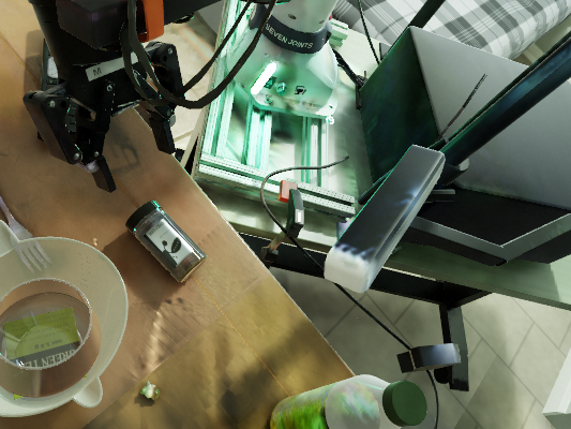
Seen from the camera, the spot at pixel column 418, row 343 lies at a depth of 170.8 centimetres.
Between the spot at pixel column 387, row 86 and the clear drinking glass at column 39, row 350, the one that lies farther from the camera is the spot at pixel column 387, row 86.
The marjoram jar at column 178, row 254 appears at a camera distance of 48.7 centimetres.
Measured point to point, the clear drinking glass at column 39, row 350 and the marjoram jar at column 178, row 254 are 16.0 centimetres apart.
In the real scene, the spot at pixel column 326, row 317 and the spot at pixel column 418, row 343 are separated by 39.4 centimetres, point to point.
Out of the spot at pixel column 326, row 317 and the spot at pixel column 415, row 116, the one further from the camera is the spot at pixel column 326, row 317.
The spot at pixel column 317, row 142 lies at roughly 82.8 centimetres from the camera.
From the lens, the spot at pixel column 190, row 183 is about 58.4 centimetres away.
